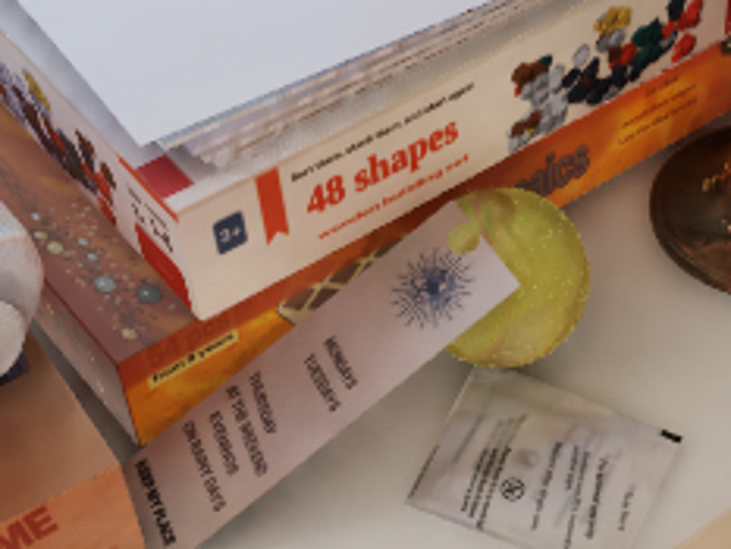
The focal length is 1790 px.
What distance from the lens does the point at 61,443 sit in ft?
1.880

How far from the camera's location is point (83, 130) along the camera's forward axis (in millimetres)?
601

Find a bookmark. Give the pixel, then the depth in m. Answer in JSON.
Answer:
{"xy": [199, 462], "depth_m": 0.612}

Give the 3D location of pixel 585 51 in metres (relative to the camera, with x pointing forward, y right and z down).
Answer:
(0.625, 0.076, -0.078)

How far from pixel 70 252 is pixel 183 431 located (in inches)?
2.86

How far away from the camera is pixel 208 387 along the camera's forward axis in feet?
2.079

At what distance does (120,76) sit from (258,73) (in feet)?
0.141

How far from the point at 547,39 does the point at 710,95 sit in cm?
12.4

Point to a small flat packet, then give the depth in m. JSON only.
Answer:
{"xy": [569, 469], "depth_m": 0.607}

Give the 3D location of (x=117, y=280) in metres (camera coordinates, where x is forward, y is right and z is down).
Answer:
(0.622, -0.083, 0.002)

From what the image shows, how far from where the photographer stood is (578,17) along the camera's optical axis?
24.10 inches

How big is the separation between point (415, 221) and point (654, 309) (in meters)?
0.095

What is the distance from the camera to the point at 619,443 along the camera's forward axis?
0.613 metres

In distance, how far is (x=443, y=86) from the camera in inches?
23.34

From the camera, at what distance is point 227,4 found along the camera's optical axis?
0.598 metres

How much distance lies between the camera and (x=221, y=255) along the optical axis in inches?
22.88
